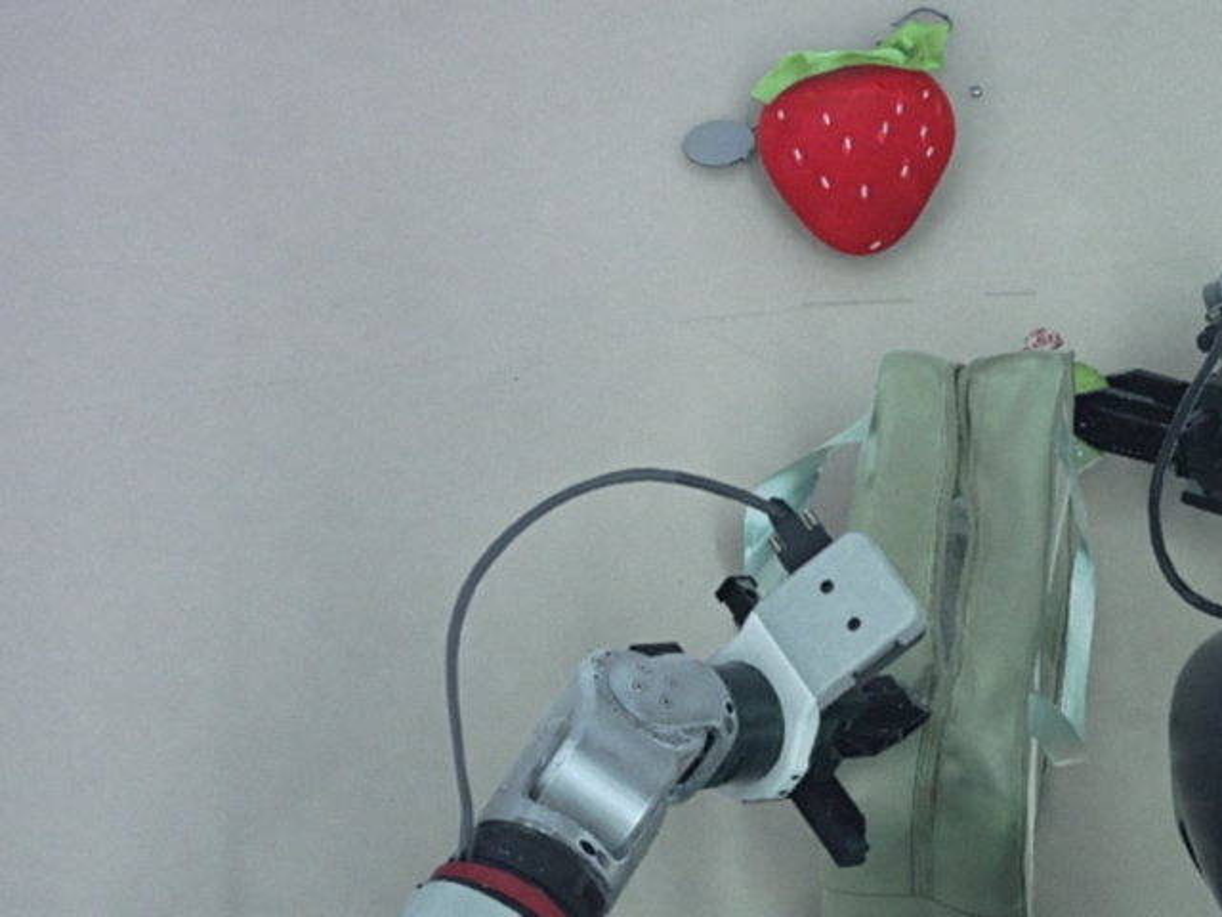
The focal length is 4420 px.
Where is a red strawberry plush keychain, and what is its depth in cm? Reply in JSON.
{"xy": [871, 172], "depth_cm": 213.5}
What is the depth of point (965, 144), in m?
2.200
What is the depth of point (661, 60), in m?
2.227
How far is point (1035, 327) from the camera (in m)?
2.137
